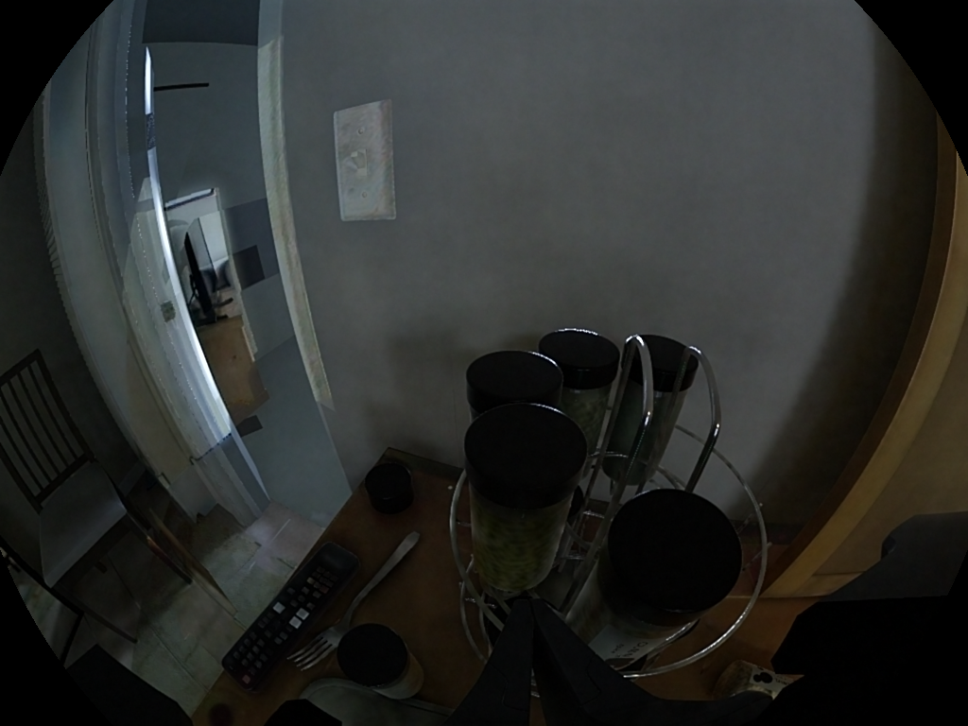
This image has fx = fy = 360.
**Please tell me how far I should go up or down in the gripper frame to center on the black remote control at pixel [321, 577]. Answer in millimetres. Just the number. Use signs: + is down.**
121

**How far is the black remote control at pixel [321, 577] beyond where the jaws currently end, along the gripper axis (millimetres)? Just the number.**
153

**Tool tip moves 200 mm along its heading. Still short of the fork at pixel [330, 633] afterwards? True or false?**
false

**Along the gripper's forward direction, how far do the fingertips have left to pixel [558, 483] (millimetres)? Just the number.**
13

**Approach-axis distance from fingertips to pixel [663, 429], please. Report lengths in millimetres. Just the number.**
76

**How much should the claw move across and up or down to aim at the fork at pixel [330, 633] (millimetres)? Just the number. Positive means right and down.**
[-146, 161]

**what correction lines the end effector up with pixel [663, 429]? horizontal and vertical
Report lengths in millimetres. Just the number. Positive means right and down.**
[81, -41]

